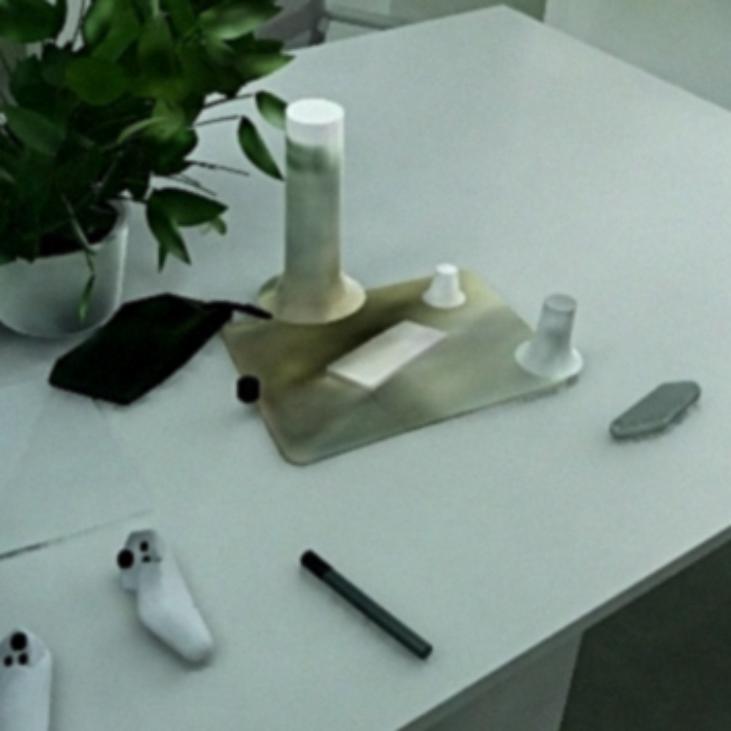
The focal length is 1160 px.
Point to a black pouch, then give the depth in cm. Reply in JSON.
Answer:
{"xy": [176, 328], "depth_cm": 127.9}

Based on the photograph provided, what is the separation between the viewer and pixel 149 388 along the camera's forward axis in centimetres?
123.9

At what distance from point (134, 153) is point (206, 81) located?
0.113 metres

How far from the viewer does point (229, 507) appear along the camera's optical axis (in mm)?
1114

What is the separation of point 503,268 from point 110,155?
513mm

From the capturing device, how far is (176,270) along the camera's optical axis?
1.447 metres

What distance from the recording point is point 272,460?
117.2 cm

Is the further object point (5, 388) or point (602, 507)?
point (5, 388)

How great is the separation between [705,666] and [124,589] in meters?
1.240

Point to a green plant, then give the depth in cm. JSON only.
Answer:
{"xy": [52, 153], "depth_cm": 116.2}

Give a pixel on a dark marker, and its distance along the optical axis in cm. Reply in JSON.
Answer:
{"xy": [309, 557], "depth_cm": 104.5}

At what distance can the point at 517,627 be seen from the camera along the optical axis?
3.315 ft

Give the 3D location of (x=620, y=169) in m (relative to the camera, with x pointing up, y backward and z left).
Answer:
(0.291, -1.727, -0.380)

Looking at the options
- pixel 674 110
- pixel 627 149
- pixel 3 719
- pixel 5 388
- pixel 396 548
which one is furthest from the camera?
pixel 674 110

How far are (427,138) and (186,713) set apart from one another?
108.5 cm

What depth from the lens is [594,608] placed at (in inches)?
40.63

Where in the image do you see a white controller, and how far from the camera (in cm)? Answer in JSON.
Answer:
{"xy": [21, 653], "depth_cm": 92.0}

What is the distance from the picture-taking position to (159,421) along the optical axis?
1213mm

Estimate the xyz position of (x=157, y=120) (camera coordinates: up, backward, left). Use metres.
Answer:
(0.246, -1.176, 0.209)

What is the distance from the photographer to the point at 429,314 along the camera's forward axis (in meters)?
1.376

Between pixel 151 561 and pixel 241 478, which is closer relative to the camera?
pixel 151 561

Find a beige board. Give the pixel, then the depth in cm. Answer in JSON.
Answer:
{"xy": [433, 353], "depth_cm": 131.1}
